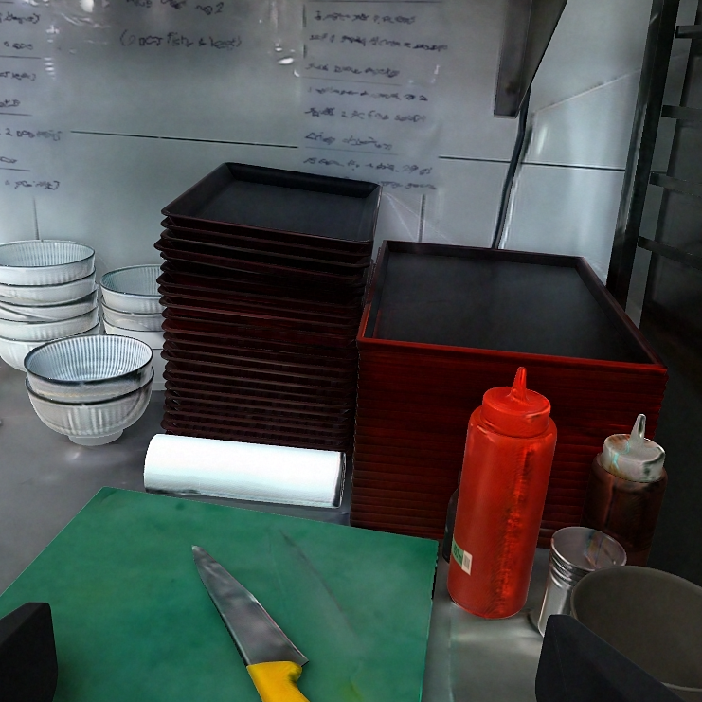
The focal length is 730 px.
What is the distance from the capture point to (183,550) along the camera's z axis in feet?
2.416

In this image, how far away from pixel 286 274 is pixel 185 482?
0.261m

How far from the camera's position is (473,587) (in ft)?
2.245

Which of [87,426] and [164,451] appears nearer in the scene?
[164,451]

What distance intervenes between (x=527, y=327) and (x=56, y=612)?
21.93 inches

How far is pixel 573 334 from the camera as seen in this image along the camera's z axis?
2.672ft

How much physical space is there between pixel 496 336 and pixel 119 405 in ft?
1.517

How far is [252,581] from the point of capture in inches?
27.57

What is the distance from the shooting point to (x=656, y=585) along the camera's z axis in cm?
57.3

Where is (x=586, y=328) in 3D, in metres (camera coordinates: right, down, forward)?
(0.270, -0.026, 0.838)

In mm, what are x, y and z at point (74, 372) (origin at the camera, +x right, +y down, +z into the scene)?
(-376, 30, 995)

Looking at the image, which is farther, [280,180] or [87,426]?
[280,180]

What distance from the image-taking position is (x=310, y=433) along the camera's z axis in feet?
2.924

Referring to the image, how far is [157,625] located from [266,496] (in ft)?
0.699

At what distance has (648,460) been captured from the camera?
667 millimetres

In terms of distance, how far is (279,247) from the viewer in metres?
0.801

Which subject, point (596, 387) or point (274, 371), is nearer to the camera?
point (596, 387)
